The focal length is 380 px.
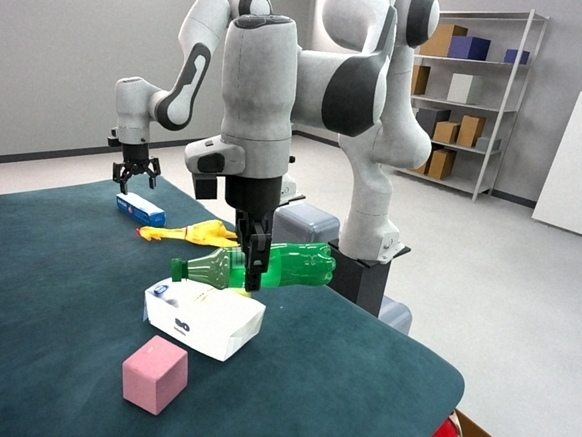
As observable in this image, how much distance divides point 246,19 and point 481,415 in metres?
1.730

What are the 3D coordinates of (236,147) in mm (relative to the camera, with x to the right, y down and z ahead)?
(-63, -82, 435)

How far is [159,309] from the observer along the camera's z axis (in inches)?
28.18

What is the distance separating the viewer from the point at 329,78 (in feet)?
1.484

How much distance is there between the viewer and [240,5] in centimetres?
108.7

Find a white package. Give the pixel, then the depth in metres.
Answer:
[209,333], 0.657 metres

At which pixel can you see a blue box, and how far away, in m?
(135, 210), 1.189 m

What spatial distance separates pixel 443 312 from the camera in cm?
215.6

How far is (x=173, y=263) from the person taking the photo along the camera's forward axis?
20.05 inches

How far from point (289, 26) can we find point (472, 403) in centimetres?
172.1

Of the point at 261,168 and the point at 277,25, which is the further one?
the point at 261,168

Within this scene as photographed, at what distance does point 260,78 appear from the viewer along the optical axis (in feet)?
1.329

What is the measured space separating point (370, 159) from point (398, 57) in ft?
0.878

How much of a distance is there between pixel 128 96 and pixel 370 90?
822mm

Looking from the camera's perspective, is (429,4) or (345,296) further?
(345,296)

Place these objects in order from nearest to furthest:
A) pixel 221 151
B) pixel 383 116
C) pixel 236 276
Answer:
pixel 221 151, pixel 236 276, pixel 383 116

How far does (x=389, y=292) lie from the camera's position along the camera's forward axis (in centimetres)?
228.9

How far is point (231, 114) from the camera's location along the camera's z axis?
1.428 ft

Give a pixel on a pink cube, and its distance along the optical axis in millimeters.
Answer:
[165,376], 576 millimeters

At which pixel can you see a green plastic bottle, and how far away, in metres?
(295, 262), 0.545 metres

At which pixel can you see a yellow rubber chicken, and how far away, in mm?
[195,235], 1076 mm

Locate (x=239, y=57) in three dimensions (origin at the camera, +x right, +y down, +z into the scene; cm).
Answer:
(-5.5, -17.2, 40.2)
